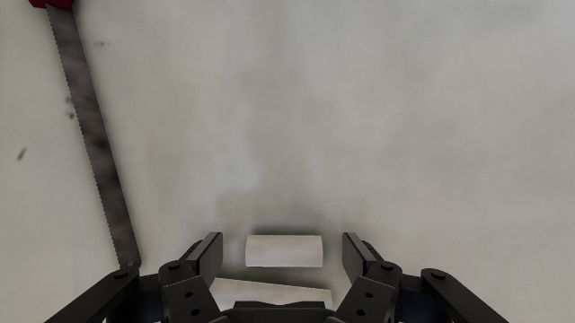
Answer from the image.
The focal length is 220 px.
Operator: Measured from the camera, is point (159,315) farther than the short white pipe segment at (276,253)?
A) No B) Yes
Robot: A
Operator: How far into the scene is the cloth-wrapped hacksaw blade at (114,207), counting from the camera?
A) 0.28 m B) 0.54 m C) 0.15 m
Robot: C
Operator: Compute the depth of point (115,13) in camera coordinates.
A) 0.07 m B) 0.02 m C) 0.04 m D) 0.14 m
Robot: D
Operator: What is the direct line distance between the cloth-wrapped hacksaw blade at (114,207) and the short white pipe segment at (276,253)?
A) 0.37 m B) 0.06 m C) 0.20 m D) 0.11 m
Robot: D
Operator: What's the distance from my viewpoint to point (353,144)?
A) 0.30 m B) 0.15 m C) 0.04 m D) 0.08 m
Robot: B
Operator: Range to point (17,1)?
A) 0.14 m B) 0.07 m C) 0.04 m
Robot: A
